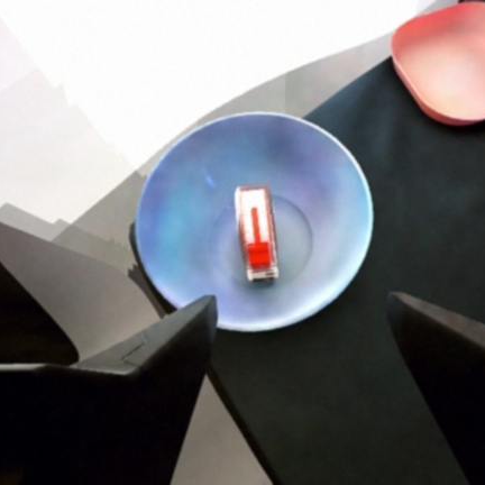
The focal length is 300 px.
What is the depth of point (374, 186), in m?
0.266
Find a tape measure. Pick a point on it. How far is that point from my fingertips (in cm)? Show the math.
Where the fingertips would meet: pixel (301, 307), depth ≈ 11.1 cm
Tape measure: pixel (255, 202), depth ≈ 19.1 cm
Forward = object depth - fingertip depth = 19.1 - 11.1 = 8.0 cm
Right of the fingertips ≈ -2.0 cm
Down from the fingertips ≈ -5.0 cm
Straight-line distance = √(forward² + right² + down²) = √(8.0² + (-2.0)² + (-5.0)²) = 9.6 cm
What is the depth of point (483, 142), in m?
0.273
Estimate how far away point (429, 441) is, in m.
0.202
